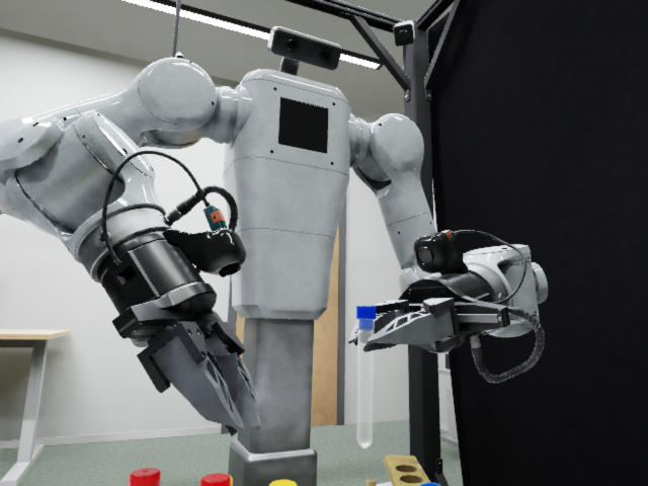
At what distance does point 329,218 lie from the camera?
740 millimetres

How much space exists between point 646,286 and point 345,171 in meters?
0.83

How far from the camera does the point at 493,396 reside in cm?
151.3

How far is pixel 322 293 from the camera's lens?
726 millimetres

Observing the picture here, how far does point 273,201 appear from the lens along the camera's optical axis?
2.295 feet

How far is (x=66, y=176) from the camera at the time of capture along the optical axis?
0.35 metres

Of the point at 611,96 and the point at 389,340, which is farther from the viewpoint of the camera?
the point at 611,96

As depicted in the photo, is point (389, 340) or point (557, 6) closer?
point (389, 340)

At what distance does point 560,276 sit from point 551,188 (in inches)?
10.32

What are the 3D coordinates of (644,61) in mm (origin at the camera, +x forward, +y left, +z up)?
(1073, -789, 447)

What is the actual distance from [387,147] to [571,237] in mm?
746

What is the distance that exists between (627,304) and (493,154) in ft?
2.15

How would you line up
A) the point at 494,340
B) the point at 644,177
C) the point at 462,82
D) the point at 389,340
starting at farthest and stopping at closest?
the point at 462,82
the point at 494,340
the point at 644,177
the point at 389,340

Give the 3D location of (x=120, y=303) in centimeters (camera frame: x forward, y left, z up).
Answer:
(33.3, 15.5, -4.6)

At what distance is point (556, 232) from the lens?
127.8 cm

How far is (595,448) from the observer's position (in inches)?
45.59

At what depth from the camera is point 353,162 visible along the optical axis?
0.82 meters
